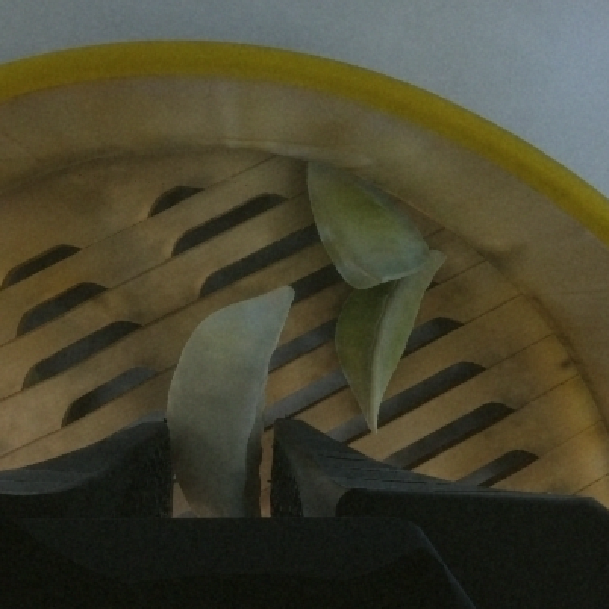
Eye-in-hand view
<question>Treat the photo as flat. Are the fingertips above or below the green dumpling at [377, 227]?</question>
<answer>below</answer>
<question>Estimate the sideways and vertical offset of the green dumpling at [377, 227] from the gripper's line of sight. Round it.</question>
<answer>right 4 cm and up 5 cm</answer>
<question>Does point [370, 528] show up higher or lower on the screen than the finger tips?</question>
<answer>lower</answer>
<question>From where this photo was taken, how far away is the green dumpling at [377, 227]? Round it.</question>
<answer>11 cm</answer>
